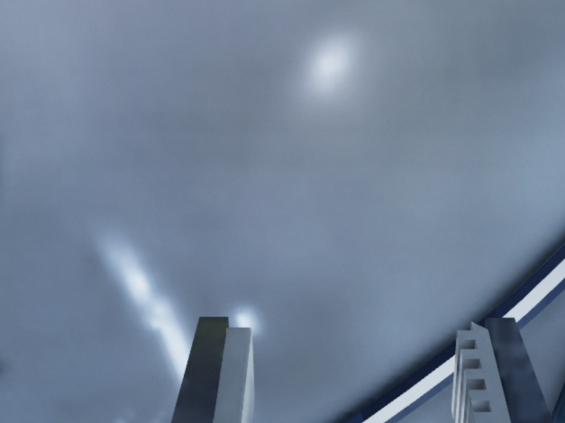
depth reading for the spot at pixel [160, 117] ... 20.1 cm
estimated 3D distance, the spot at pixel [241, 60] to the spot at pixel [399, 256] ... 5.1 cm
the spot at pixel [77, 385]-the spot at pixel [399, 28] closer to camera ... the spot at pixel [399, 28]
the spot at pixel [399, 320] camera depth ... 21.9 cm
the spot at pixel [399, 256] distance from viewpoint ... 21.2 cm
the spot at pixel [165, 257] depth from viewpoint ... 21.4 cm
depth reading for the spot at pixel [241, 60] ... 19.5 cm
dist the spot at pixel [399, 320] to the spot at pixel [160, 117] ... 6.4 cm
